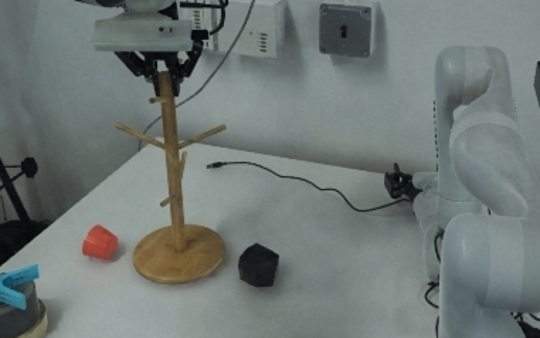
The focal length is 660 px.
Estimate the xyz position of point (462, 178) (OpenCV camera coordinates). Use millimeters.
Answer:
(234, 10, 804)

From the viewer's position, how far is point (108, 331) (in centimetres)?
104.1

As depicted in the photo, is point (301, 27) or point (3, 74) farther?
point (3, 74)

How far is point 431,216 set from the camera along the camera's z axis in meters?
1.183

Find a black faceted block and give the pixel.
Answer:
(255, 264)

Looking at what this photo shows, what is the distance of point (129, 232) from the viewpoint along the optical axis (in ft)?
4.179

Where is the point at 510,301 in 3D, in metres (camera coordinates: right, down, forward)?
(0.229, 0.125, 0.637)

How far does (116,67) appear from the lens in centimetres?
158.4

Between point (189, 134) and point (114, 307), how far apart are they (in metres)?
0.600

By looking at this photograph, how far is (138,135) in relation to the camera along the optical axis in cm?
108.5

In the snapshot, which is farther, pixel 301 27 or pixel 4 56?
pixel 4 56

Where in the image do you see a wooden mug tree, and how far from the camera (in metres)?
[169, 253], 1.184 metres

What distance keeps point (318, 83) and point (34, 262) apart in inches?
26.27

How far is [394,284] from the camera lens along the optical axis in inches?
44.24

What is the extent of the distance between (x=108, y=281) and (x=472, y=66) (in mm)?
692

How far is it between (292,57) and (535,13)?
1.620 feet

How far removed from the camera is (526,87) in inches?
50.05

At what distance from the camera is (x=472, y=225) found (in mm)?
648
